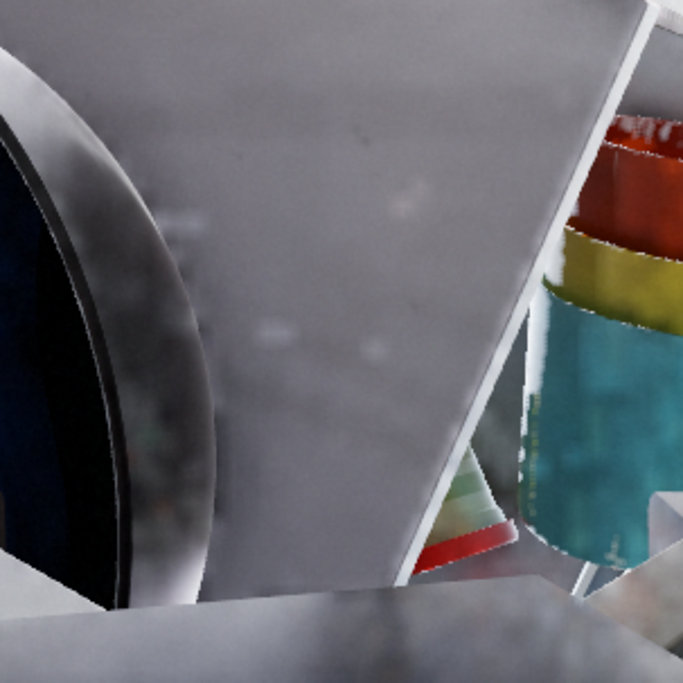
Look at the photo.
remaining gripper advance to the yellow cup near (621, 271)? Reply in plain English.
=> That'd be 20 cm.
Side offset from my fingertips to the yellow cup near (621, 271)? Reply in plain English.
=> Should be 8 cm right.
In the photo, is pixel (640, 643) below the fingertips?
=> Yes.
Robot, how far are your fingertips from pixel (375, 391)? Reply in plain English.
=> Roughly 5 cm.
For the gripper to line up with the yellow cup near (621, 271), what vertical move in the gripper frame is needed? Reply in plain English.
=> Move 2 cm up.
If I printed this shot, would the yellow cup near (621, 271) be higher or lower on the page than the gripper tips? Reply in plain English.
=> In the shot, the yellow cup near (621, 271) appears higher than the gripper tips.
